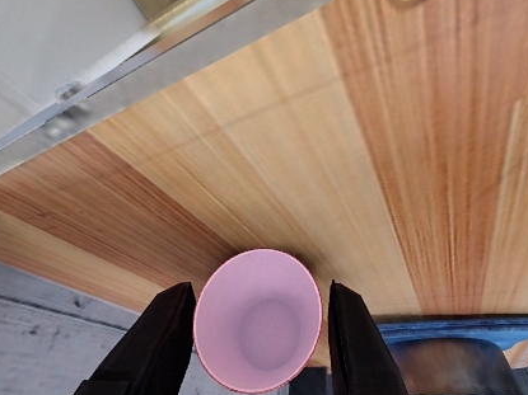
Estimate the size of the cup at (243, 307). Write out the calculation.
Real span ≈ 4.2 cm
Edges: (211, 275), (303, 367)
Span in the image = sqrt((303 - 211)^2 + (367 - 275)^2) = 130 px
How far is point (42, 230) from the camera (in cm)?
9.4
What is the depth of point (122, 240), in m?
0.10
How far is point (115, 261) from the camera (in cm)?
11.1
